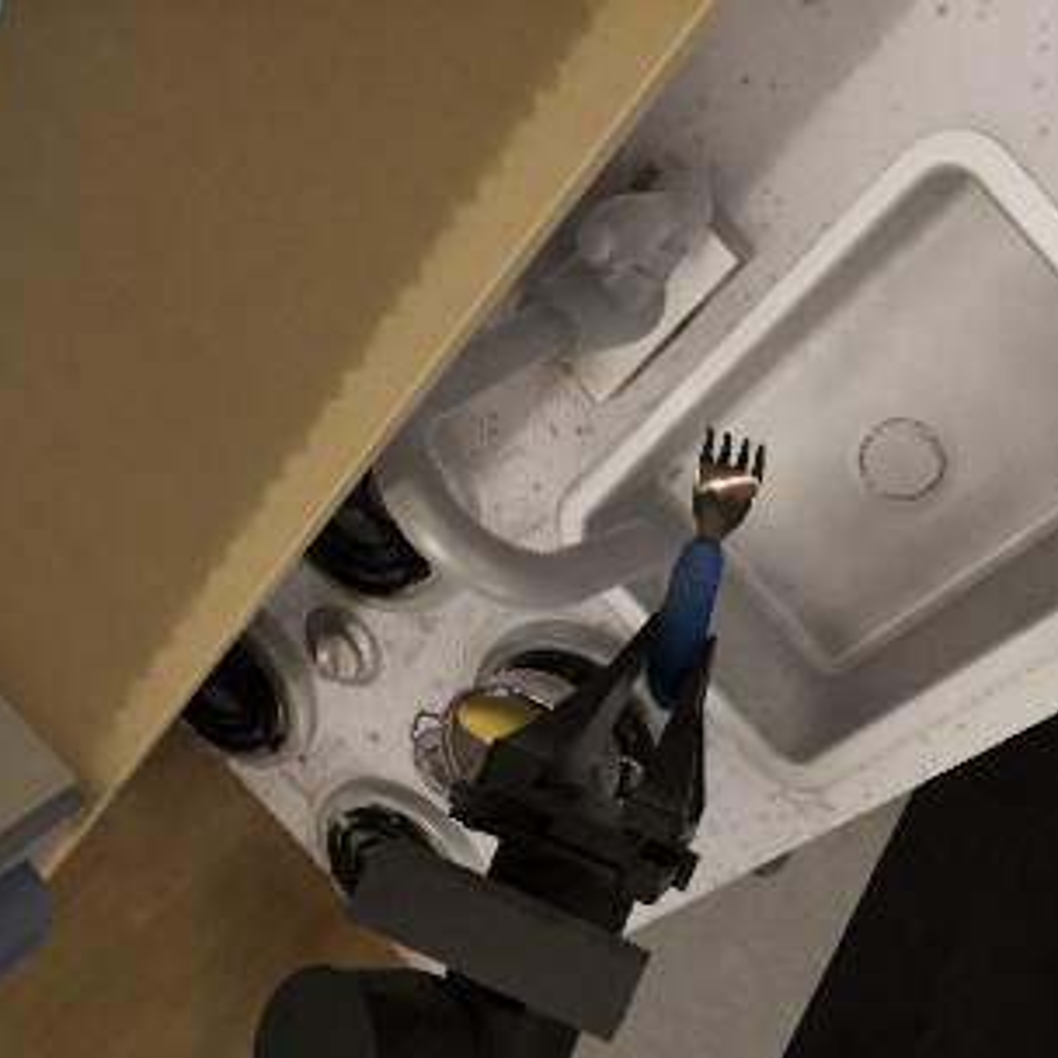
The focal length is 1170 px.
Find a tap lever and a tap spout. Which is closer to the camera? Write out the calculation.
Tap lever: at (642, 227), depth: about 38.0 cm
Tap spout: at (461, 541), depth: about 34.1 cm
Compare the depths: 34.1 < 38.0
Closer: tap spout
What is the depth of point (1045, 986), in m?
0.839
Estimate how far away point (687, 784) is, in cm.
42.4
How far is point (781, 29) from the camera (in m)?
0.412
